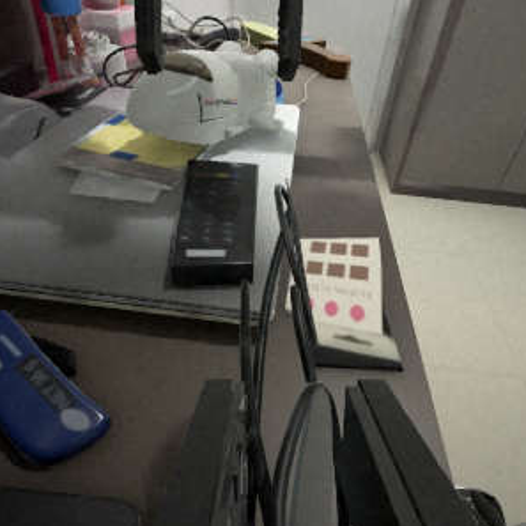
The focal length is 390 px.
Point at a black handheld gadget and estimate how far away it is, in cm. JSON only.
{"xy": [206, 250], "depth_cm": 23.3}
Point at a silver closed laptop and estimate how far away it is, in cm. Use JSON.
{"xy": [107, 241], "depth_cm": 25.9}
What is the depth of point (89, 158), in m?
0.327
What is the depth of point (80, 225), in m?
0.271
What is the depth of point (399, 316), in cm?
25.8
